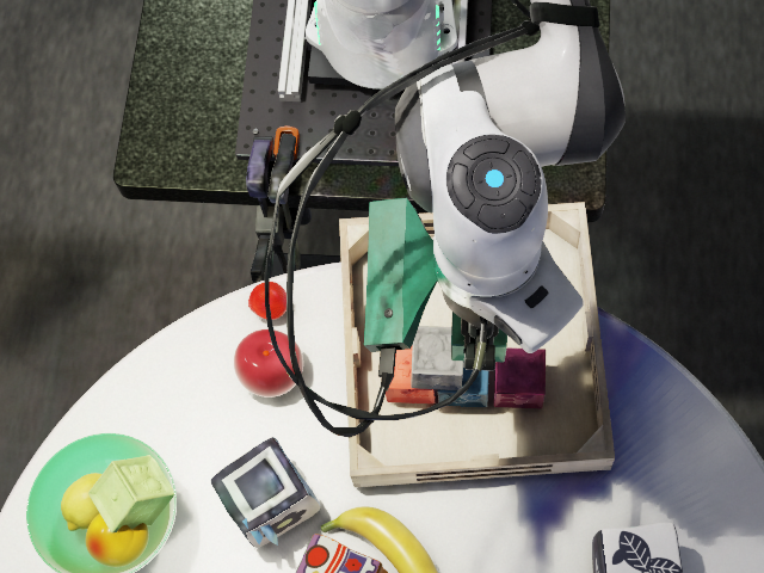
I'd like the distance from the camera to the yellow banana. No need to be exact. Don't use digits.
one hundred thirty-seven centimetres
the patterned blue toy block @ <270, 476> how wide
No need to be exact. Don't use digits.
eight centimetres
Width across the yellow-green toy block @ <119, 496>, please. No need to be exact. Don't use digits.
seven centimetres
